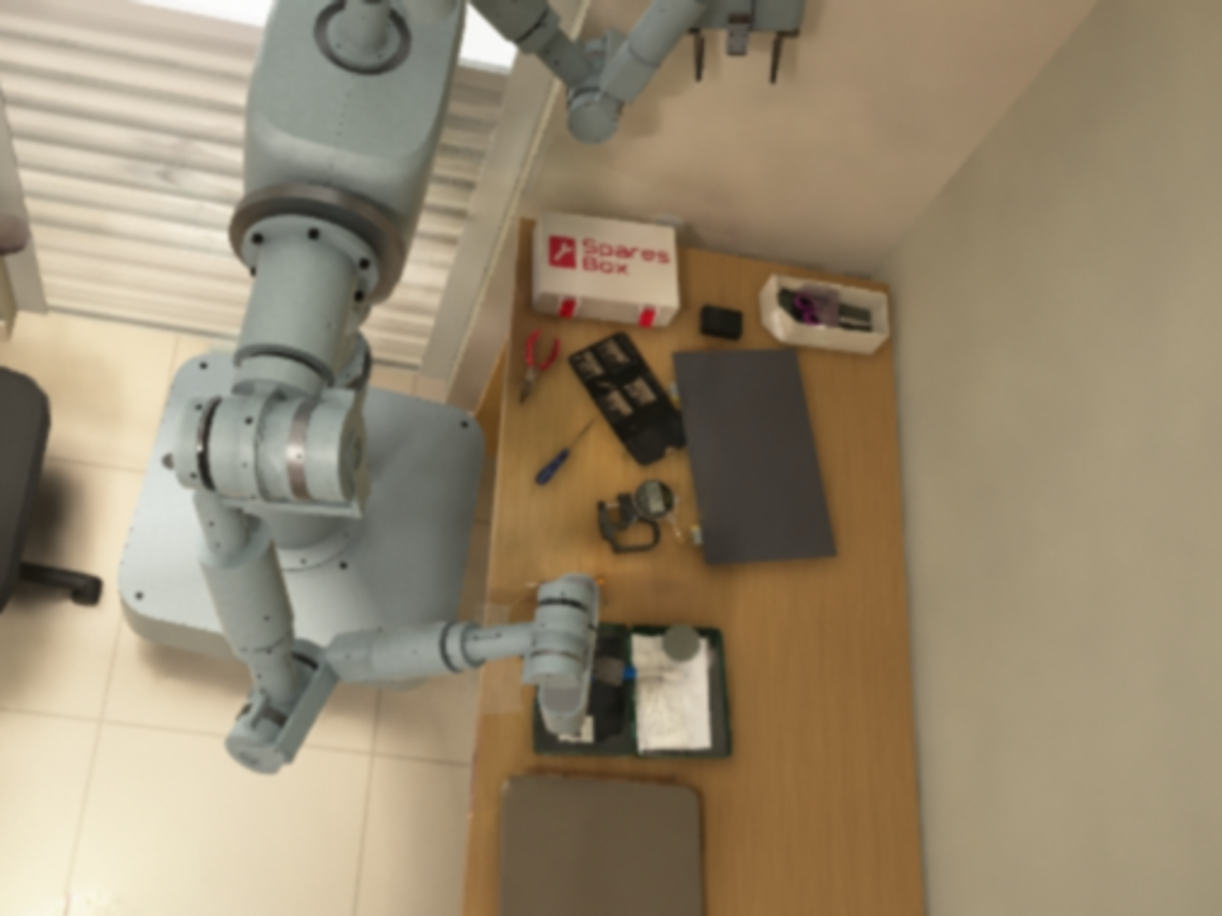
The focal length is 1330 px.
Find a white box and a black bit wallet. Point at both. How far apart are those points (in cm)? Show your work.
White box: pixel (644, 285), depth: about 196.9 cm
Black bit wallet: pixel (642, 410), depth: about 194.6 cm
Gap in the image plane: about 18.6 cm
Depth gap = 196.9 - 194.6 = 2.3 cm
Distance = sqrt(gap in the image plane^2 + depth gap^2) = sqrt(18.6^2 + 2.3^2) = 18.7 cm
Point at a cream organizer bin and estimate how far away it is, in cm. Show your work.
Pixel: (861, 343)
Opposite edges: (759, 304), (889, 326)
Span in the image = sqrt((889 - 759)^2 + (326 - 304)^2) = 132 px
Actual span: about 19.9 cm
Distance from the camera = focal length * actual span / span in the image = 1330 * 19.9 / 132 = 200.5 cm
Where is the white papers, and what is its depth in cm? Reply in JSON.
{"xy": [666, 731], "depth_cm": 174.9}
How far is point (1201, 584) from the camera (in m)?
1.32
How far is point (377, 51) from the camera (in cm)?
123.9
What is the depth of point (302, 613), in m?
2.19
